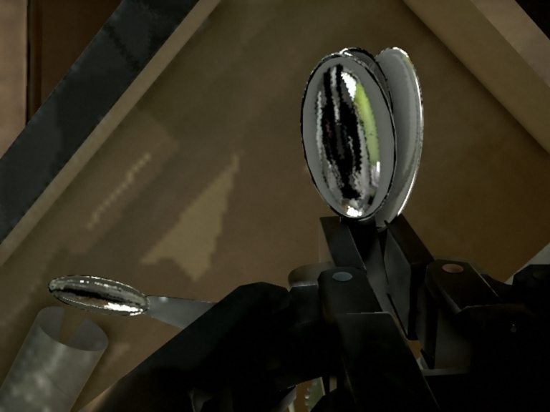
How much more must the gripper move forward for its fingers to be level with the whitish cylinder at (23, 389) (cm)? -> about 14.0 cm
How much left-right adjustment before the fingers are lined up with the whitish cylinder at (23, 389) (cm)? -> 17.6 cm left
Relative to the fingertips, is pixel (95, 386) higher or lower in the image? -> lower
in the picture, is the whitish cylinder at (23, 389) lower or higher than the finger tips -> lower
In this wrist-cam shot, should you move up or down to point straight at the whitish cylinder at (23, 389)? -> down
